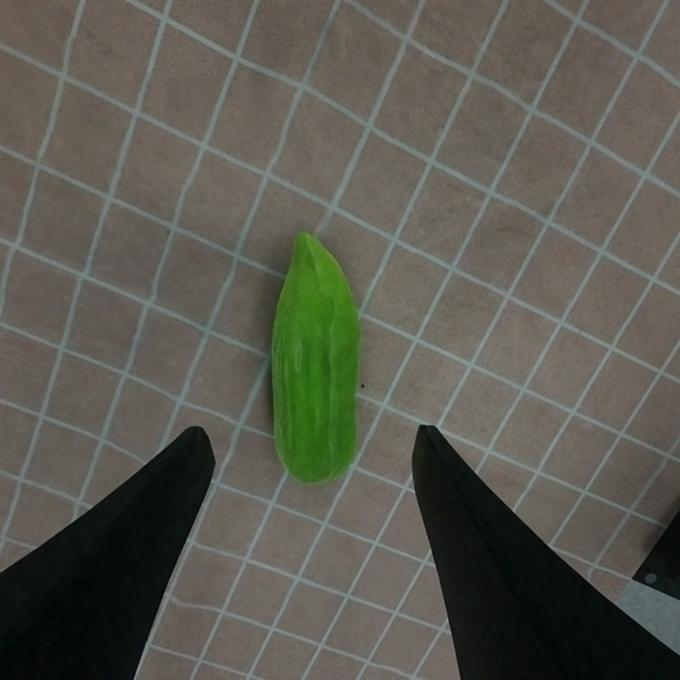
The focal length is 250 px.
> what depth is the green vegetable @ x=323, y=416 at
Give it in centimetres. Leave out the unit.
11.7
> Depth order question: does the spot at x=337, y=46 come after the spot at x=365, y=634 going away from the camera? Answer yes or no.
No.
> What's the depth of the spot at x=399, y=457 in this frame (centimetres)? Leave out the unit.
16.9
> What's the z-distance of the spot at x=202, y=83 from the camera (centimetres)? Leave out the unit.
13.5
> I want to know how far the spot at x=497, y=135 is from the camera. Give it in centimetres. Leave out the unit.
14.2
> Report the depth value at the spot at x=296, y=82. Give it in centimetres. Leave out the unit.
13.3
